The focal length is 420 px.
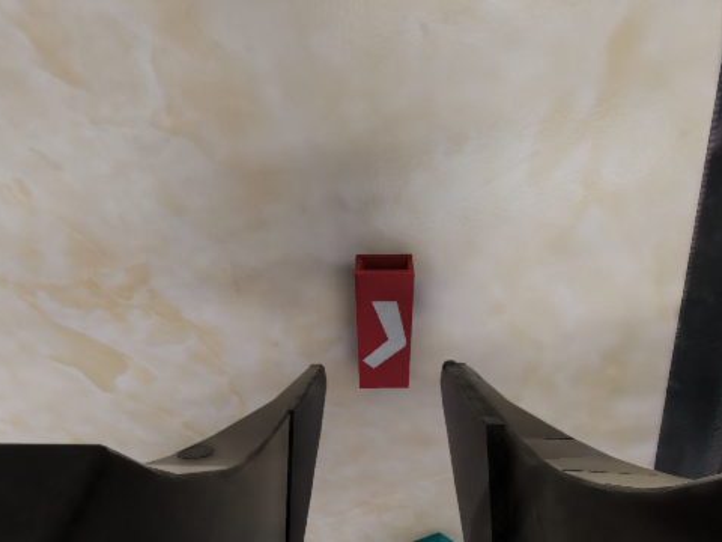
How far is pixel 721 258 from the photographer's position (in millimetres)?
151

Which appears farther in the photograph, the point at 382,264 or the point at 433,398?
the point at 433,398

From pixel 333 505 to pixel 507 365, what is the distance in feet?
0.479

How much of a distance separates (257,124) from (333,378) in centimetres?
11.4

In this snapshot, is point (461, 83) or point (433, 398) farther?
point (433, 398)

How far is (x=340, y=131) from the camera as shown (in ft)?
0.426

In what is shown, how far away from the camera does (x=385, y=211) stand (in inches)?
5.68

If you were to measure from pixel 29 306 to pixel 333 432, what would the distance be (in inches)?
5.62

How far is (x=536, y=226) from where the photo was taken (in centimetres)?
14.5

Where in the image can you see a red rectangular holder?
[381,354]

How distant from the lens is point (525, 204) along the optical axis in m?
0.141

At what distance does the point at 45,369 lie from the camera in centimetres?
19.4

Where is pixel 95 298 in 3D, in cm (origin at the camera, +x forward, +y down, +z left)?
(17.0, 1.1, 10.4)

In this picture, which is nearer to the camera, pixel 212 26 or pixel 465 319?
pixel 212 26

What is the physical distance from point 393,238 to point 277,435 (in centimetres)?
8.1

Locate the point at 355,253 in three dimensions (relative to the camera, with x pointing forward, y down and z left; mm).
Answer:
(154, -6, 2)

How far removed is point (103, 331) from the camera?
0.180 meters

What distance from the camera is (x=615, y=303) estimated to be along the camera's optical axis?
6.41 inches
